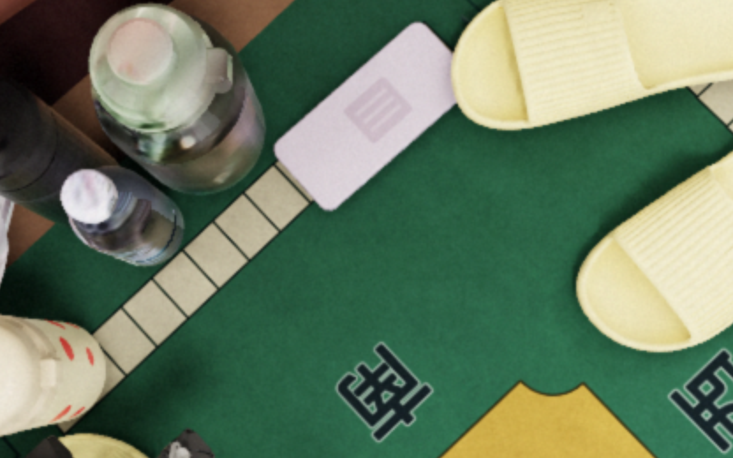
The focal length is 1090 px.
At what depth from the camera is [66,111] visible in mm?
837

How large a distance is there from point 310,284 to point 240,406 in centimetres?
10.6

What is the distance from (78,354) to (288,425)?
0.552ft

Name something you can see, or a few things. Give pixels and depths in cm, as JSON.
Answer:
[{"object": "green lidded bottle", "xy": [221, 118], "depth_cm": 67.0}, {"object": "lilac rectangular slab", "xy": [423, 66], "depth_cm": 82.9}]

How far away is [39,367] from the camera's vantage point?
2.148 ft

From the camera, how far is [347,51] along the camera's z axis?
0.841 meters

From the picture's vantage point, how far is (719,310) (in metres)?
0.779

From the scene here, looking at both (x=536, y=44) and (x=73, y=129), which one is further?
(x=536, y=44)

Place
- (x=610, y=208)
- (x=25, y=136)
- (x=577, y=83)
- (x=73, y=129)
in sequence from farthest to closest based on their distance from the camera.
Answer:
(x=610, y=208) > (x=577, y=83) > (x=73, y=129) > (x=25, y=136)

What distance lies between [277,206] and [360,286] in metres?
0.087

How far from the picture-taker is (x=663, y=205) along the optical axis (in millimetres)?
777

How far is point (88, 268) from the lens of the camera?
2.698ft

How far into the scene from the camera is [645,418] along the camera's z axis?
0.809 m

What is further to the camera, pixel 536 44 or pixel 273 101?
pixel 273 101

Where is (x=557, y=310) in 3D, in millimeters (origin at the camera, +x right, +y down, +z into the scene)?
(141, 61, 818)

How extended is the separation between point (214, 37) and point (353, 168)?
0.611 ft

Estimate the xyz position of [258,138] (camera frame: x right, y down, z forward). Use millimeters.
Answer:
(-79, -66, 790)

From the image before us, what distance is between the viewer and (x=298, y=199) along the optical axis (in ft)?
2.716
